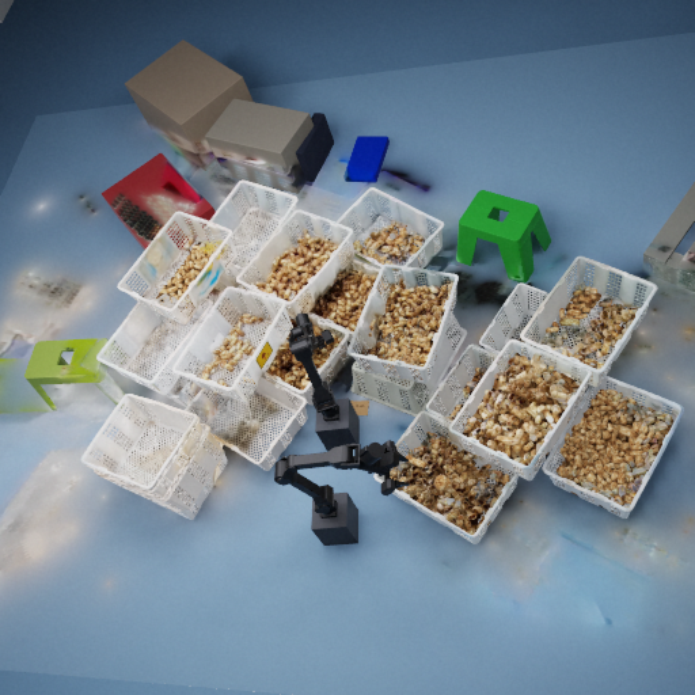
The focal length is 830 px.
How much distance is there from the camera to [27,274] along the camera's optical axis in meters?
4.63

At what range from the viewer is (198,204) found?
4.31 metres

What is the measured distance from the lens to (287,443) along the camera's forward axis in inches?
142.63

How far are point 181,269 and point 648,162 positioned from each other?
89.62 inches

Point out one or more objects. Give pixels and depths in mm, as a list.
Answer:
- white basket (201, 337): 3696 mm

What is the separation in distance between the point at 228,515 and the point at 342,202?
1743 mm

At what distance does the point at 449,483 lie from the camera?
126.48 inches

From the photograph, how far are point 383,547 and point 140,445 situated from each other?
117.4 cm

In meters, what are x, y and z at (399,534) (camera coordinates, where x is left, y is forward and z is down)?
(-0.206, 3.273, 0.737)

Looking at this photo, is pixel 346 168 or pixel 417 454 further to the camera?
pixel 346 168

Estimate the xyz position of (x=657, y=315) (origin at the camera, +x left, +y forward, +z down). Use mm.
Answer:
(-1313, 3510, -135)

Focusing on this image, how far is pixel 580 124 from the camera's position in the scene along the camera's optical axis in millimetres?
4208

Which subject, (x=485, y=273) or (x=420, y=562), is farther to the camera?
(x=485, y=273)

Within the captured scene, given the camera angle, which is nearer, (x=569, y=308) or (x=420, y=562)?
(x=420, y=562)

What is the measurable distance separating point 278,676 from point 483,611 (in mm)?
801

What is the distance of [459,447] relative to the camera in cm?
336.6

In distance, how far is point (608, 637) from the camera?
2.88 m

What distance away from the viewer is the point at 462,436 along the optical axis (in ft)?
10.03
